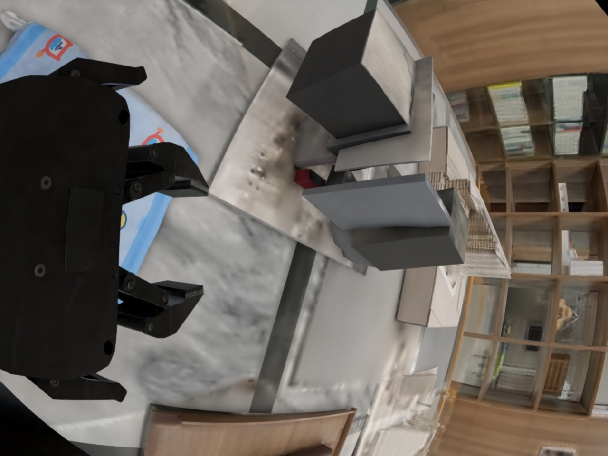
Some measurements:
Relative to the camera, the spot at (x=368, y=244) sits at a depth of 14.4 in.
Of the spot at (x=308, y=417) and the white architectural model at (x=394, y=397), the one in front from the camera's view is the spot at (x=308, y=417).
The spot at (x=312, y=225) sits 16.7 in from the camera.
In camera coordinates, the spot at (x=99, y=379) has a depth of 2.9 in.
